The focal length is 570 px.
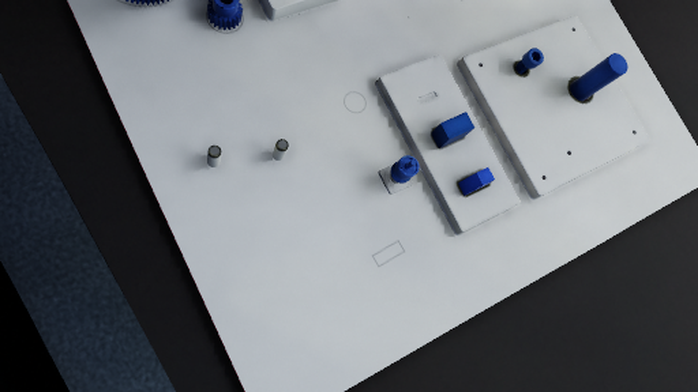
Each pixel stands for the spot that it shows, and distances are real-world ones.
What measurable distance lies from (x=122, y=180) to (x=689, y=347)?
1.295ft

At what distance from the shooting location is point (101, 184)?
13.00 inches

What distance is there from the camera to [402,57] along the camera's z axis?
399 mm

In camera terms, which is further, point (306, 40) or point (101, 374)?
point (101, 374)

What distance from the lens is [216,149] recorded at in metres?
0.327

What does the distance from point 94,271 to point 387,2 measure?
908mm

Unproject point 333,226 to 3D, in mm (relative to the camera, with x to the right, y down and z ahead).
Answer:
(-10, 19, 352)

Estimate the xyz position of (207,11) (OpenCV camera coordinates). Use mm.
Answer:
(-89, -116, 361)

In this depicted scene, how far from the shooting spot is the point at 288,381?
12.63 inches

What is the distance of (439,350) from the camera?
1.165ft

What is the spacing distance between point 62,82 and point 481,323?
0.297 m

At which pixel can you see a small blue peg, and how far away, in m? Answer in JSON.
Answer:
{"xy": [406, 169], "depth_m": 0.349}

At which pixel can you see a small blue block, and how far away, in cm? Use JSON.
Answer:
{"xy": [464, 184], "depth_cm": 36.8}

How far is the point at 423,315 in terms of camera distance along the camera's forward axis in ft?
1.154

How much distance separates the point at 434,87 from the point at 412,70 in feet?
0.062

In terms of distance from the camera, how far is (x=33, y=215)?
1.099 metres

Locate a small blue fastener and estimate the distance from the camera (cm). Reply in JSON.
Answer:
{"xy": [532, 57], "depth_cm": 39.4}

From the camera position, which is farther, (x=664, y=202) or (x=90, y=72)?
(x=664, y=202)

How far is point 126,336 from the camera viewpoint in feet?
3.553

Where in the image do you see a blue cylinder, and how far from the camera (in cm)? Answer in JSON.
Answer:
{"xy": [618, 67], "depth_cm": 38.2}

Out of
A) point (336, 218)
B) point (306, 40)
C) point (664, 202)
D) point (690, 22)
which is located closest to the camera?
point (336, 218)
